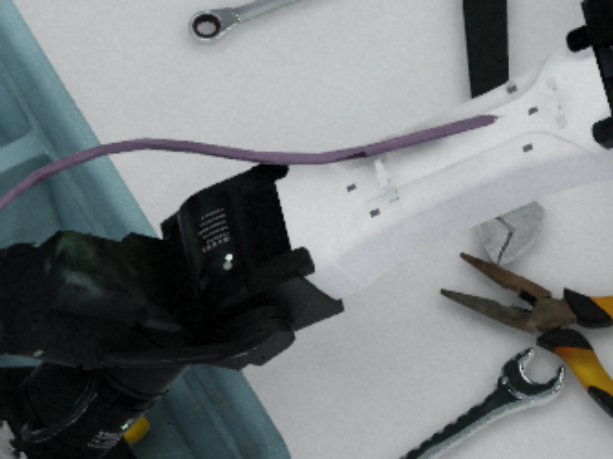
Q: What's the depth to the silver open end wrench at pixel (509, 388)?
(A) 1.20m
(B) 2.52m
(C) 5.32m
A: B
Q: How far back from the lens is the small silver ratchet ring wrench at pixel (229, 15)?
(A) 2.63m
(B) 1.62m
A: A
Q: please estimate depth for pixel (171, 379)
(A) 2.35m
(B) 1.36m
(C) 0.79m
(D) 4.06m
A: A
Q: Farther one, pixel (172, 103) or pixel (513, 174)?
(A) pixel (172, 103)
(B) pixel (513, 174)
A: A
